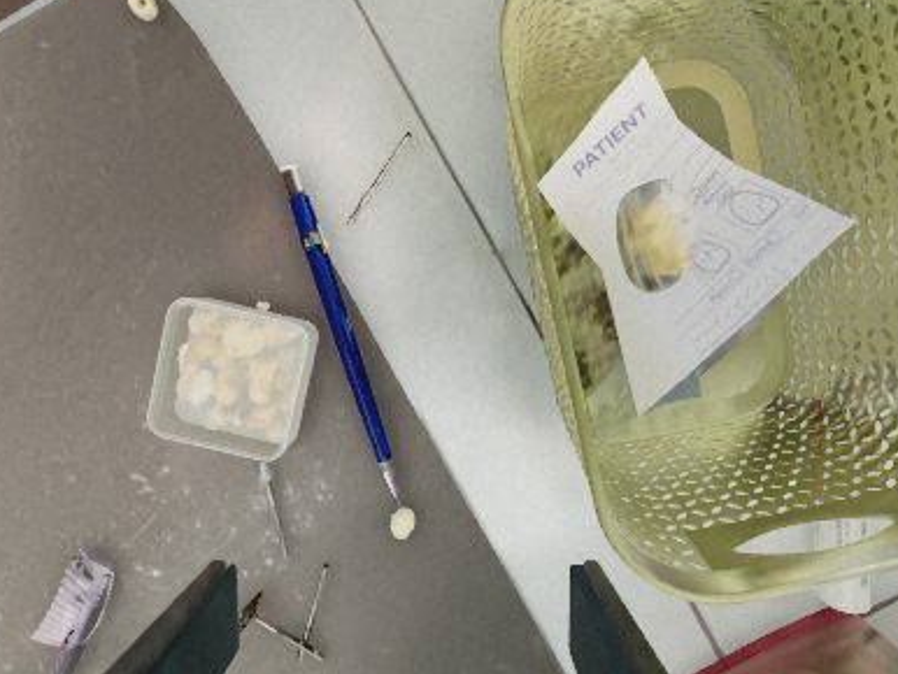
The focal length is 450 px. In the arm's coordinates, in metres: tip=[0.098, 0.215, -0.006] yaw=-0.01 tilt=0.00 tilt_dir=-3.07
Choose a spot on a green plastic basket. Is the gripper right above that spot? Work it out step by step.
Green plastic basket: at (566, 333)
Going straight down, the gripper lands at: (426, 460)
Error right in the picture ≈ 0.038 m
Error up in the picture ≈ 0.064 m
Picture right, in the arm's axes = (cos(yaw), sin(yaw)) = (cos(-0.01), sin(-0.01)) = (1.000, -0.010)
Picture up, in the arm's axes = (-sin(yaw), cos(yaw)) = (0.010, 1.000)
Move = error right × picture right + error up × picture up = 0.038 × (1.000, -0.010) + 0.064 × (0.010, 1.000) = (0.039, 0.064) m
Target = tip + move = (0.098, 0.215) + (0.039, 0.064) = (0.137, 0.279) m
Length of the move = √(0.039² + 0.064²) = 0.075 m
Lined up (within 0.02 m)? 0.075 ≥ 0.02, so no
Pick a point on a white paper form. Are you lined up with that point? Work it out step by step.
White paper form: at (682, 321)
Going straight down, the gripper lands at: (426, 460)
Error right in the picture ≈ 0.102 m
Error up in the picture ≈ 0.061 m
Picture right, in the arm's axes = (cos(yaw), sin(yaw)) = (cos(-0.01), sin(-0.01)) = (1.000, -0.010)
Picture up, in the arm's axes = (-sin(yaw), cos(yaw)) = (0.010, 1.000)
Move = error right × picture right + error up × picture up = 0.102 × (1.000, -0.010) + 0.061 × (0.010, 1.000) = (0.103, 0.060) m
Target = tip + move = (0.098, 0.215) + (0.103, 0.060) = (0.201, 0.275) m
Length of the move = √(0.103² + 0.060²) = 0.119 m
Lined up (within 0.02 m)? 0.119 ≥ 0.02, so no
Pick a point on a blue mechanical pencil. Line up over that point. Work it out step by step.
Blue mechanical pencil: at (350, 345)
Going straight down, the gripper lands at: (426, 460)
Error right in the picture ≈ -0.031 m
Error up in the picture ≈ 0.052 m
Picture right, in the arm's axes = (cos(yaw), sin(yaw)) = (cos(-0.01), sin(-0.01)) = (1.000, -0.010)
Picture up, in the arm's axes = (-sin(yaw), cos(yaw)) = (0.010, 1.000)
Move = error right × picture right + error up × picture up = -0.031 × (1.000, -0.010) + 0.052 × (0.010, 1.000) = (-0.030, 0.052) m
Target = tip + move = (0.098, 0.215) + (-0.030, 0.052) = (0.068, 0.267) m
Length of the move = √((-0.030)² + 0.052²) = 0.060 m
Lined up to begin with (within 0.02 m)? 0.060 ≥ 0.02, so no
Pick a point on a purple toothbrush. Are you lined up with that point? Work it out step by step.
Purple toothbrush: at (87, 572)
Going straight down, the gripper lands at: (426, 460)
Error right in the picture ≈ -0.142 m
Error up in the picture ≈ -0.044 m
Picture right, in the arm's axes = (cos(yaw), sin(yaw)) = (cos(-0.01), sin(-0.01)) = (1.000, -0.010)
Picture up, in the arm's axes = (-sin(yaw), cos(yaw)) = (0.010, 1.000)
Move = error right × picture right + error up × picture up = -0.142 × (1.000, -0.010) + (-0.044) × (0.010, 1.000) = (-0.142, -0.043) m
Target = tip + move = (0.098, 0.215) + (-0.142, -0.043) = (-0.044, 0.172) m
Length of the move = √((-0.142)² + (-0.043)²) = 0.148 m
Lined up (within 0.02 m)? 0.148 ≥ 0.02, so no
